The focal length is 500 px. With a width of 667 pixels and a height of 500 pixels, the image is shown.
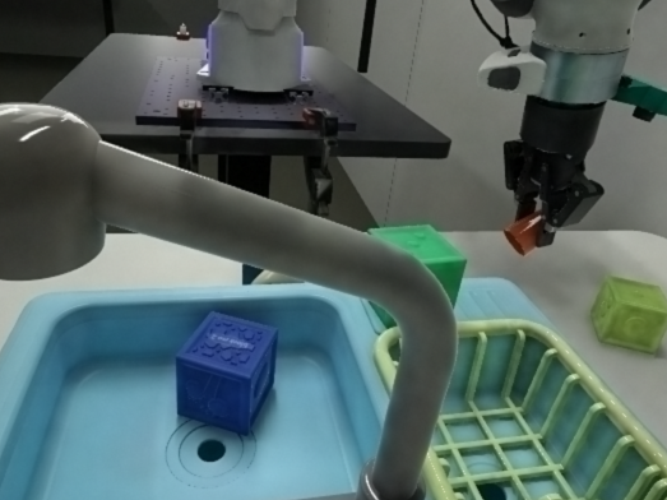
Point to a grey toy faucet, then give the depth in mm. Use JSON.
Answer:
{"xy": [21, 217], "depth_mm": 95}

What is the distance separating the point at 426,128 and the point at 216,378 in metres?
0.59

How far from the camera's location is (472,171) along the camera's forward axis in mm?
1397

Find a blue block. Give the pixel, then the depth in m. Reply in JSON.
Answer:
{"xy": [221, 385], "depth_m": 0.328}

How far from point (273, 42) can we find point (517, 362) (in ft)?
1.91

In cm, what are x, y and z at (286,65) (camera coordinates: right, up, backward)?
(-7.4, 28.7, -77.1)

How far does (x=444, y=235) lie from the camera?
0.72 meters

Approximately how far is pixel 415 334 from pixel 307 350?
278 mm

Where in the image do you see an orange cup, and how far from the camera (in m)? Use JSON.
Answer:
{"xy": [523, 239], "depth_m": 0.594}

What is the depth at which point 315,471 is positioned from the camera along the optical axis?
12.88 inches

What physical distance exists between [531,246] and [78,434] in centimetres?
49.7

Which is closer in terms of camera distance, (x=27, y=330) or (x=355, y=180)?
(x=27, y=330)

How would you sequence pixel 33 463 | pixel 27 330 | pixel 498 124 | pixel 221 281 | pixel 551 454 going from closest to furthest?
pixel 33 463
pixel 27 330
pixel 551 454
pixel 221 281
pixel 498 124

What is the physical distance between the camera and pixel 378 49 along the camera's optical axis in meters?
2.16

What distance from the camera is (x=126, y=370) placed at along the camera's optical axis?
1.249 ft

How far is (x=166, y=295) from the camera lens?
0.37 meters

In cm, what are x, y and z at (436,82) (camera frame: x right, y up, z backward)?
(32.9, 53.8, -160.3)

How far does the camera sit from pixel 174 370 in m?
0.39

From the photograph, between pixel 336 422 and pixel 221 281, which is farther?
pixel 221 281

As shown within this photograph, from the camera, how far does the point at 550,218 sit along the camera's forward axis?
0.56 m
